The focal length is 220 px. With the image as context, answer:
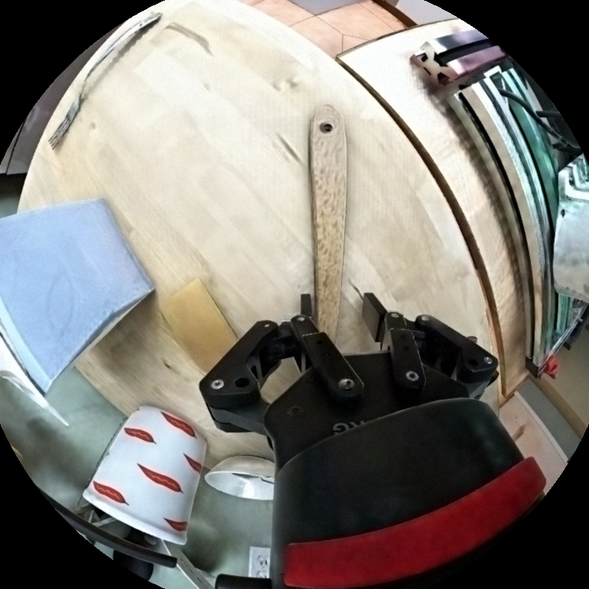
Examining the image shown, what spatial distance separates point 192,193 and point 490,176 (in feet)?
0.921

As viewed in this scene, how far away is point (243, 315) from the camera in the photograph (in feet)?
0.618

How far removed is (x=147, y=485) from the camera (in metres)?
0.140

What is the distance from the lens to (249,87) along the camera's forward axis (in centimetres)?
11.6

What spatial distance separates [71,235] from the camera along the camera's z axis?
0.101m

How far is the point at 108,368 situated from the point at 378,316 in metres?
0.343

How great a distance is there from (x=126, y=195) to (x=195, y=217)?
0.259 ft

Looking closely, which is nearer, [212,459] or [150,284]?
[150,284]

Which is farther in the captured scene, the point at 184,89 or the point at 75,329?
the point at 184,89

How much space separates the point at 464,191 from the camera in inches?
5.84

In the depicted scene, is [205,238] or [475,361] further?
[205,238]

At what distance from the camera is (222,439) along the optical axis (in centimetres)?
26.9

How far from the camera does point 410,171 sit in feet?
0.461

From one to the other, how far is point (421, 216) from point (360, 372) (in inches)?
5.59

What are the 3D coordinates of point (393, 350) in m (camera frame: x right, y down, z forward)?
(0.042, 0.024, 0.086)

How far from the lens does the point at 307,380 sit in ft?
0.267

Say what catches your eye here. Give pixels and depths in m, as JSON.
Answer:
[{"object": "white container", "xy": [156, 498], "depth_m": 0.135}, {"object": "wooden spoon", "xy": [327, 214], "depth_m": 0.149}]

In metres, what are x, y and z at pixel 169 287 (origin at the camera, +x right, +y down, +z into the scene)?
(-0.113, -0.006, 0.179)
